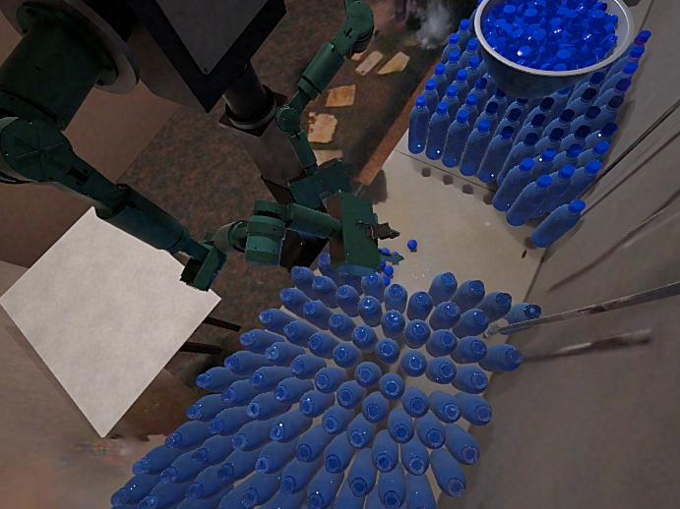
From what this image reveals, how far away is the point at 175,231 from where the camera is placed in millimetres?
563

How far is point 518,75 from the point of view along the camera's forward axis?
0.70 metres

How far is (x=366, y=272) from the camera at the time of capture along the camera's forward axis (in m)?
0.59

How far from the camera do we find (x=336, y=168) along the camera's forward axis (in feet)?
2.62

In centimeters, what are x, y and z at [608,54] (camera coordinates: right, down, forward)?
(60.4, -45.2, 69.0)

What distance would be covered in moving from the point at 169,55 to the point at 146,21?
0.178ft

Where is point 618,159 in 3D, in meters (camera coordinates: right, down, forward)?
(0.540, -0.186, 0.590)

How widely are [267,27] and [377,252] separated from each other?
557 millimetres

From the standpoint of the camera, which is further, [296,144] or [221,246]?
[296,144]

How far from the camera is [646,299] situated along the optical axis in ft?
0.99

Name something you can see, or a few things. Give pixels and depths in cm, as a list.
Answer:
- metal pot [505,78]: 73.1 cm
- open bottle [465,453]: 56.5 cm
- long thin grey strip [612,306]: 34.7 cm

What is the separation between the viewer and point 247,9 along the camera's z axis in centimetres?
62.8

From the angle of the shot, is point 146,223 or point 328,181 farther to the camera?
point 328,181

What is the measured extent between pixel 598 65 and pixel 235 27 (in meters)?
0.75

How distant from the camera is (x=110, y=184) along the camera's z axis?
0.46m

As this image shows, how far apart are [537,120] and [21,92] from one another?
98.4 centimetres

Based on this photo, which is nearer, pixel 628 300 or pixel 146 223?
pixel 628 300

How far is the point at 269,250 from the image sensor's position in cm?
46.1
